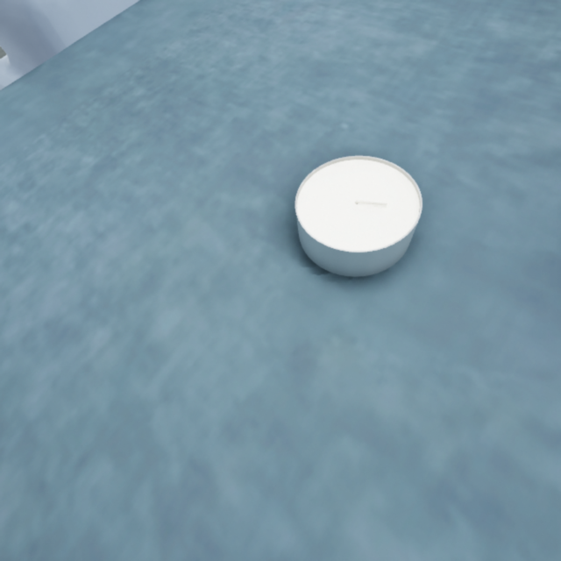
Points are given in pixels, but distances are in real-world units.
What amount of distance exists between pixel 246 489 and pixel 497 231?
107 mm

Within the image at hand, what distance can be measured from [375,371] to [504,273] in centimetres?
5.0

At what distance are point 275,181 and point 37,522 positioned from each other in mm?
127

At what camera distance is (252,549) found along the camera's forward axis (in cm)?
7.5

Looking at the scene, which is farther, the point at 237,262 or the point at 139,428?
the point at 237,262

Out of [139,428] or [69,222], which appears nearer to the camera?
[139,428]

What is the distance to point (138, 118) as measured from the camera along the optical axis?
160 millimetres

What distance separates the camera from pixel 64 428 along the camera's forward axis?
94mm

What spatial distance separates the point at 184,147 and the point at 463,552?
0.163 m

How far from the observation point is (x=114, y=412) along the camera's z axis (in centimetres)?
9.5

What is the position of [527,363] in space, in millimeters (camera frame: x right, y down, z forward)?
(66, 22, 86)

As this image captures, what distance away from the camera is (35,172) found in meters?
0.152

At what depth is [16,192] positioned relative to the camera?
0.147 metres

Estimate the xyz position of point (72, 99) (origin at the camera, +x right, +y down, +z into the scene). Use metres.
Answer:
(-0.114, -0.099, 0.177)

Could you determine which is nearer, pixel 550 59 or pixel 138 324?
pixel 138 324

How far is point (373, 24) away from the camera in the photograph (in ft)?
0.564

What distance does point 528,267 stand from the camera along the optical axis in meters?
0.098
